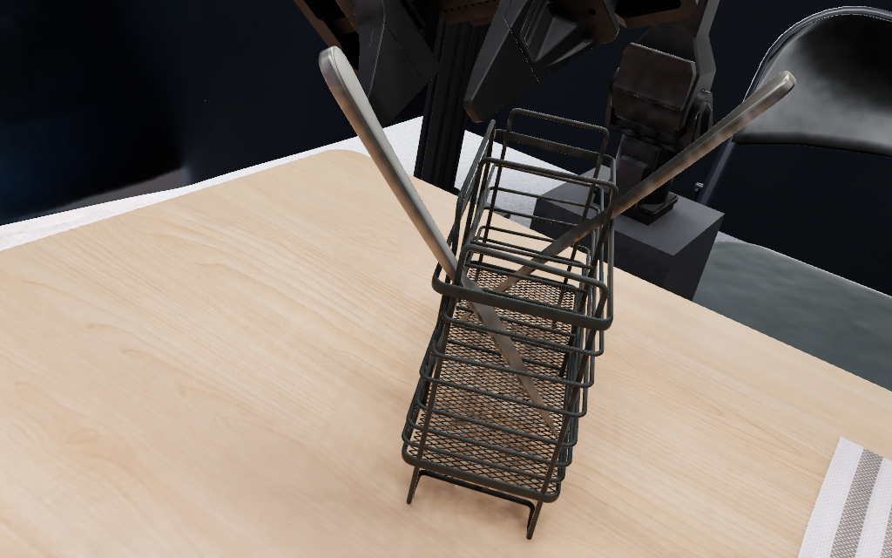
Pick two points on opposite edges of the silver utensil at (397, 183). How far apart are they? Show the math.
Physical size ≈ 10.8 cm
Opposite edges: (324, 49), (451, 280)
Size in the image = √((451 − 324)² + (280 − 49)²) = 264 px
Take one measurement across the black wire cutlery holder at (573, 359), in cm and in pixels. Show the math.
Physical size ≈ 7.4 cm
Opposite edges: (441, 297), (604, 344)
Size in the image = √((604 − 441)² + (344 − 297)²) = 170 px
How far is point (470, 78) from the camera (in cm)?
31.3
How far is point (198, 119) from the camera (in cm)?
155.0
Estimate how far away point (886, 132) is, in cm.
106.6
